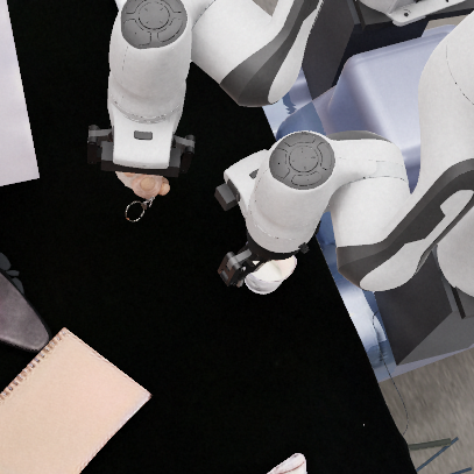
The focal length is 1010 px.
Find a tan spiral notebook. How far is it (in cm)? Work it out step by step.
Position in the image: (37, 423)
Edge pixels: (11, 383), (93, 456)
Apparent size = √((93 − 11)² + (456 − 383)²) = 110 px
Physical size ≈ 14.5 cm
Depth = focal length × physical size ÷ apparent size = 1010 × 14.5 ÷ 110 = 133.1 cm
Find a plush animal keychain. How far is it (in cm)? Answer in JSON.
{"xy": [155, 183], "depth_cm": 127.7}
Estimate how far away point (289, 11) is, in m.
1.076
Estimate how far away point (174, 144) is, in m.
1.264
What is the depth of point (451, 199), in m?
1.014
